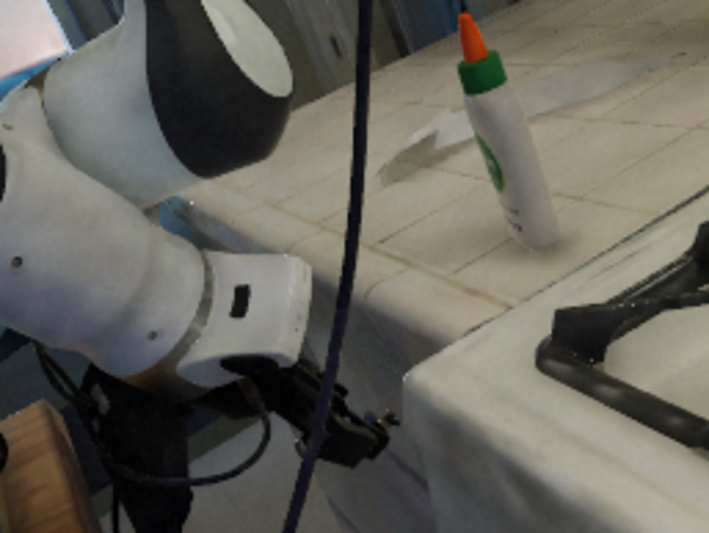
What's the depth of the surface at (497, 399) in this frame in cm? 42
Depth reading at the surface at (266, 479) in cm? 221
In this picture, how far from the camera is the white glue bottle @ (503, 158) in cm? 52
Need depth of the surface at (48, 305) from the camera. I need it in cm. 45
